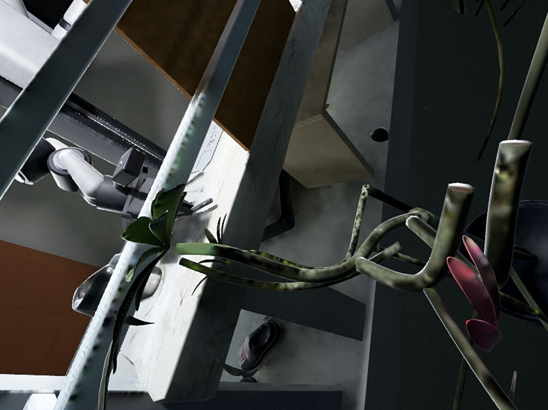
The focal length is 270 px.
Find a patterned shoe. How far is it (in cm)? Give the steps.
Location: (264, 339)
Edges: (240, 366), (276, 322)
Apparent size = √((276 − 240)² + (366 − 322)²) = 57 px
Physical size ≈ 20.8 cm
Depth = focal length × physical size ÷ apparent size = 270 × 20.8 ÷ 57 = 98.5 cm
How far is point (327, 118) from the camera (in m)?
0.760
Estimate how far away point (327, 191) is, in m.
1.074
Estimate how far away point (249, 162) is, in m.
0.473
